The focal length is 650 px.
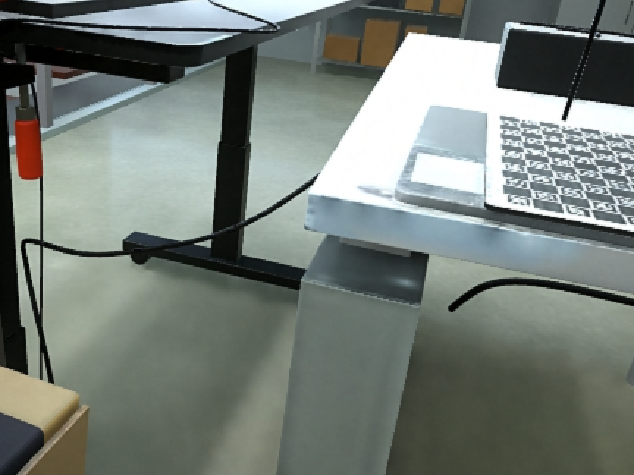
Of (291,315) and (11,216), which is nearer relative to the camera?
(11,216)

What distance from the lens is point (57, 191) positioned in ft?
7.246

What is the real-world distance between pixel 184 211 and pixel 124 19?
5.316ft

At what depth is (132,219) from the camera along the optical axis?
207.9cm

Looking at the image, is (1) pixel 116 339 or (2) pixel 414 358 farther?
(2) pixel 414 358

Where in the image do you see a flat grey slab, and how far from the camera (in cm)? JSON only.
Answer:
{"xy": [458, 147], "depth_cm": 58.3}

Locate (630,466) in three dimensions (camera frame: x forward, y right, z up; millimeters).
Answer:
(1345, 608, -447)

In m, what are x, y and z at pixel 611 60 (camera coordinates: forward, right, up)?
(0.881, 0.387, 0.235)

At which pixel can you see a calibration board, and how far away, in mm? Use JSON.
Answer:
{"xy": [620, 166], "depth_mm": 570}

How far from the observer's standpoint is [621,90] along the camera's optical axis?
0.893 meters

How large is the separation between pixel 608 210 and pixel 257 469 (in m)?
0.902

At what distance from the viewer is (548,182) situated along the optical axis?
19.87 inches

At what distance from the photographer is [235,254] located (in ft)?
5.631

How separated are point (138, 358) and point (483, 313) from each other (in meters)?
0.940

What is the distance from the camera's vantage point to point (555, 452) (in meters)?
1.351

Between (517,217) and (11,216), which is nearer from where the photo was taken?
(517,217)

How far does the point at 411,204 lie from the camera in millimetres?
463

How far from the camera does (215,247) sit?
1722 mm

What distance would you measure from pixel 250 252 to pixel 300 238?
0.210 metres
